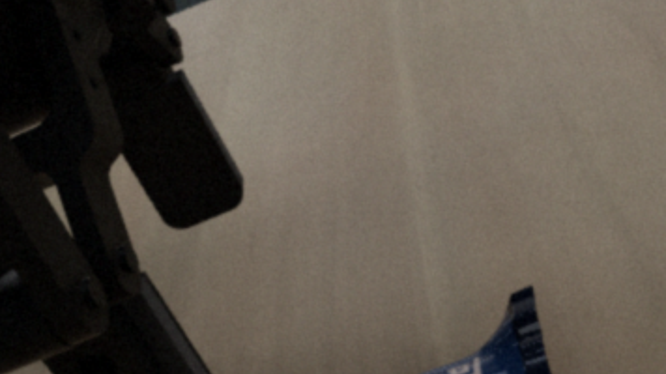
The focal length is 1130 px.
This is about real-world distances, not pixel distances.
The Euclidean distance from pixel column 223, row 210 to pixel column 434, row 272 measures 3.9 in.
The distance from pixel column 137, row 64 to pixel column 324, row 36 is 12.2 in.
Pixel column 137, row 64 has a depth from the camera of 10.5 in.
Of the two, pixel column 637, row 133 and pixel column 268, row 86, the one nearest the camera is pixel column 637, row 133.
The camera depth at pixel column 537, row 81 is 17.2 in.
